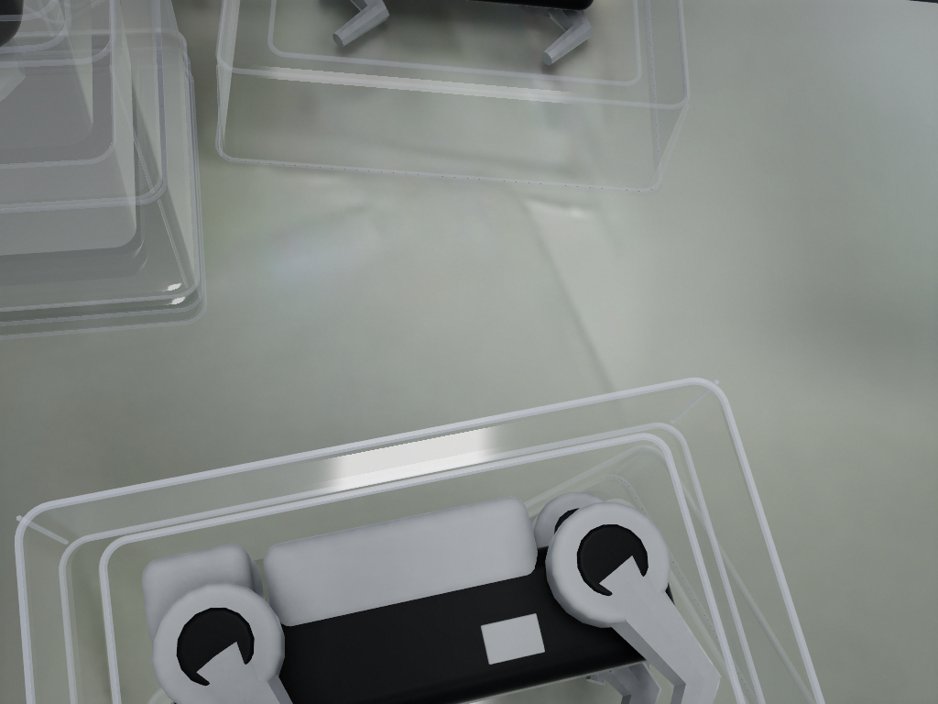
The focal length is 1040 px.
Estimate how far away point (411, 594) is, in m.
0.217
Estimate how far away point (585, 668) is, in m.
0.218
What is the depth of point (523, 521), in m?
0.225
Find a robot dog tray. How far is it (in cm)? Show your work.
Pixel: (463, 131)
Edges: (218, 98), (688, 98)
Size in the image = 688 - 218 = 470 px
True size ≈ 15.8 cm
Depth = focal length * true size / size in the image = 1040 * 15.8 / 470 = 35.0 cm
